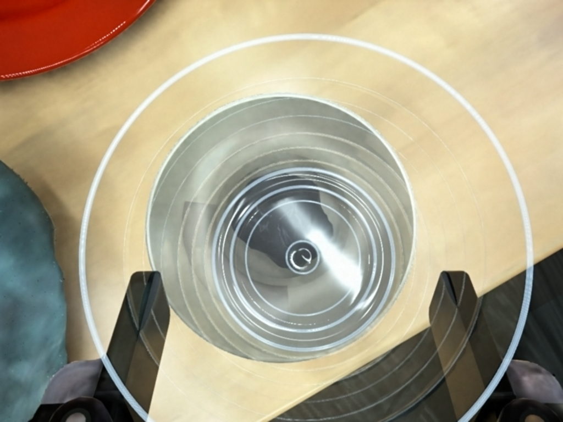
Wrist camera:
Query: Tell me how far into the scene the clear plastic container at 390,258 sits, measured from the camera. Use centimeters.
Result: The clear plastic container at 390,258 sits about 16.4 centimetres away.
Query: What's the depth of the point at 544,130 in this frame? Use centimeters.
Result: Roughly 29.0 centimetres from the viewpoint.
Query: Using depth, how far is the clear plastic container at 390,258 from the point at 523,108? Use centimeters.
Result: 18.4 centimetres or so.
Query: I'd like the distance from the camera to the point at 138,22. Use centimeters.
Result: The camera is 29.0 centimetres from the point at 138,22.
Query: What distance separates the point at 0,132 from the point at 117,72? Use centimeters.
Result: approx 8.0 centimetres
